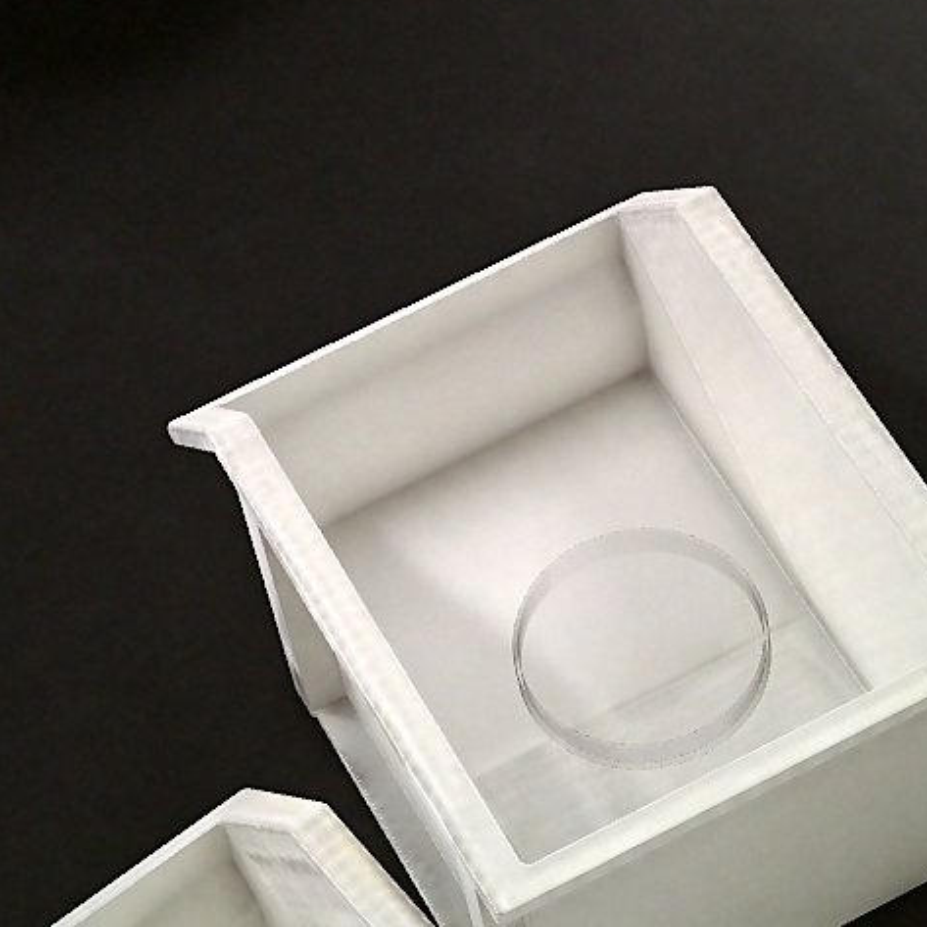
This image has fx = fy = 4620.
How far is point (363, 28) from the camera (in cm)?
148.5
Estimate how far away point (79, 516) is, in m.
1.40
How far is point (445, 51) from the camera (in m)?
1.48
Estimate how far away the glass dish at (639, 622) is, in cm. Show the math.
True size ≈ 7.6 cm
Edge pixels: (513, 649), (770, 649)
Size in the image = 770 - 513 = 257 px
Distance = focal length * true size / size in the image = 4620 * 7.6 / 257 = 136.6 cm
